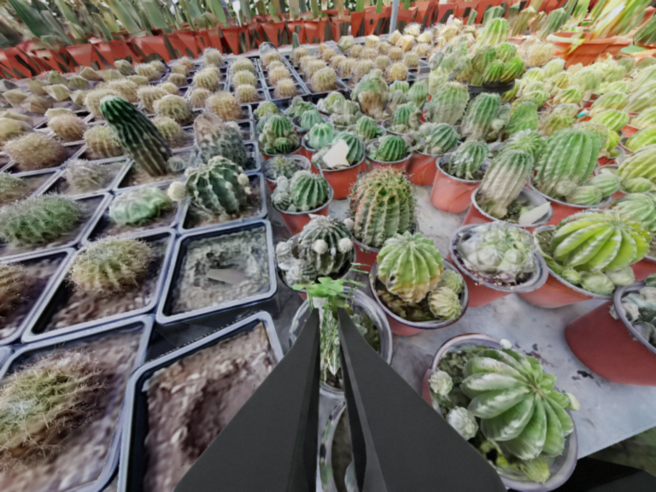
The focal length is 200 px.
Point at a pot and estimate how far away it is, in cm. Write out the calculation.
Position in the image: (288, 197)
Edge pixels: (277, 211), (327, 181)
Apparent size = √((327 - 277)² + (211 - 181)²) = 58 px
Real size ≈ 10.8 cm
Depth = focal length · real size / apparent size = 200 · 10.8 / 58 = 37.2 cm
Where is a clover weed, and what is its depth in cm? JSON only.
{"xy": [317, 291], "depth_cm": 8.7}
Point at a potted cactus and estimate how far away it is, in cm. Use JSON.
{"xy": [105, 270], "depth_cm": 24.9}
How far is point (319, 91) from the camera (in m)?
0.725
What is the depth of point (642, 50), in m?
0.828
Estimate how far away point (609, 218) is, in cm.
23.9
